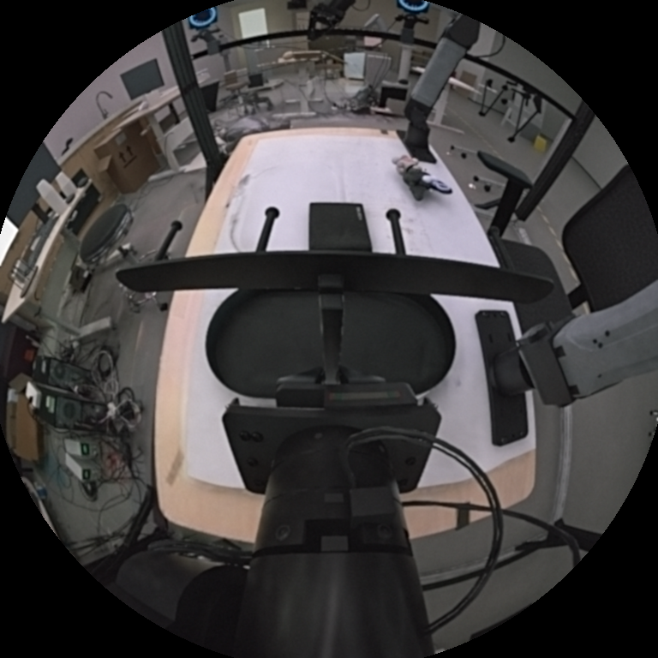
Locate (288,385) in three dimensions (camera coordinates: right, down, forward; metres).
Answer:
(-0.021, 0.029, 0.115)

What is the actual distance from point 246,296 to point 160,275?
211 millimetres

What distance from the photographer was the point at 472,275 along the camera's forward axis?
87 millimetres

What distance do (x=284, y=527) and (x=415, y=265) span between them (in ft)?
0.33

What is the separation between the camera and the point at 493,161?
41.7cm

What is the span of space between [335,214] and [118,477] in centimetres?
148.8

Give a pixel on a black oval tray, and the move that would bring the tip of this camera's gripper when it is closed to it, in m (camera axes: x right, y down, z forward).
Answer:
[394, 318], offset (0.083, -0.053, 0.097)

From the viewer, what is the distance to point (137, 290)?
0.11 m

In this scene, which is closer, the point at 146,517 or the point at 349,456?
the point at 349,456

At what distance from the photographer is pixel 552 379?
0.14m

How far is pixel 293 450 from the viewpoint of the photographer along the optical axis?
0.09 meters

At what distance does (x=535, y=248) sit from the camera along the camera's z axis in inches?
24.59

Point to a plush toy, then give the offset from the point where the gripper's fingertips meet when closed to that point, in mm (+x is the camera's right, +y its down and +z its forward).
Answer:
(415, 180), offset (161, -319, 164)

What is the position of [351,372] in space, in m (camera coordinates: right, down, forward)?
(0.015, 0.028, 0.149)

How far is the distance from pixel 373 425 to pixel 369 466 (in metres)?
0.02

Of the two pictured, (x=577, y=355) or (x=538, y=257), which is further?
(x=538, y=257)

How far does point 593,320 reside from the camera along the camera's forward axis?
4.06 inches

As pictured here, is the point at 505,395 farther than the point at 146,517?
No

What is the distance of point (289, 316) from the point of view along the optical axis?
297 mm
